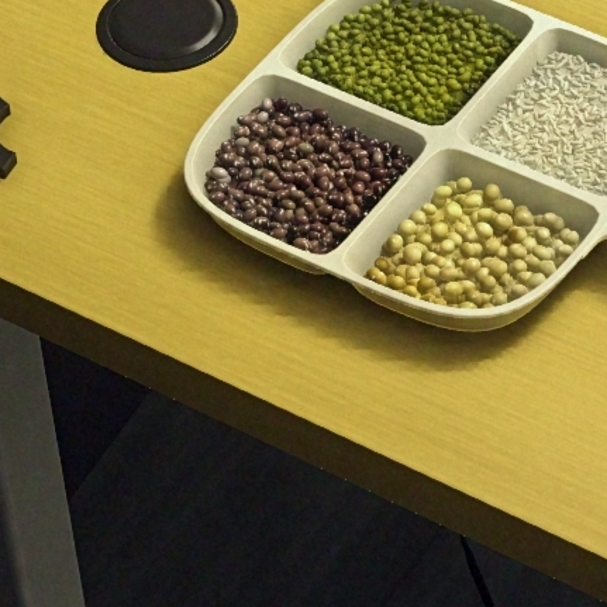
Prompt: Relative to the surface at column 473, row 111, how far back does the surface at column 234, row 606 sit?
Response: 81.0cm more distance.

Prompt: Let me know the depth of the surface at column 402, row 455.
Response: That's 106.1cm.

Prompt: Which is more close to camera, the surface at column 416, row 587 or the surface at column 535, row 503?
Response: I'd say the surface at column 535, row 503.

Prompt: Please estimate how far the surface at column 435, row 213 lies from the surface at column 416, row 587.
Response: 86.4cm

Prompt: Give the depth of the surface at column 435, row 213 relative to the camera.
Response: Roughly 113.1cm from the viewpoint.

